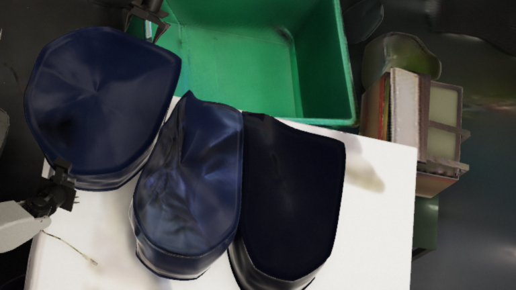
**Judging by the image, how wide do you think the navy blue bag at column 202, row 167 is? Roughly is fine.**
The real width of the navy blue bag at column 202, row 167 is about 0.3 meters.

**how long is the thing, the navy blue bag at column 202, row 167
Roughly is fine.**
The overall length of the navy blue bag at column 202, row 167 works out to 0.5 meters.

